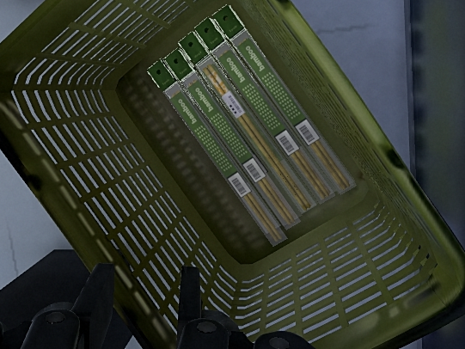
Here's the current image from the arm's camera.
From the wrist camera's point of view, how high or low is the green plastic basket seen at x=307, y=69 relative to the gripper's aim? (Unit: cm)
up 8.9 cm

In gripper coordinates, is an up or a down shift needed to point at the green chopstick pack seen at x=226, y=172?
down

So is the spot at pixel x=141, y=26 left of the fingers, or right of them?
left

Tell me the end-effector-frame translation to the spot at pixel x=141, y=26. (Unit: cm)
left 4.7 cm / up 14.5 cm / forward 38.5 cm

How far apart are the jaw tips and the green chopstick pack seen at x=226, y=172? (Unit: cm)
44.0 cm

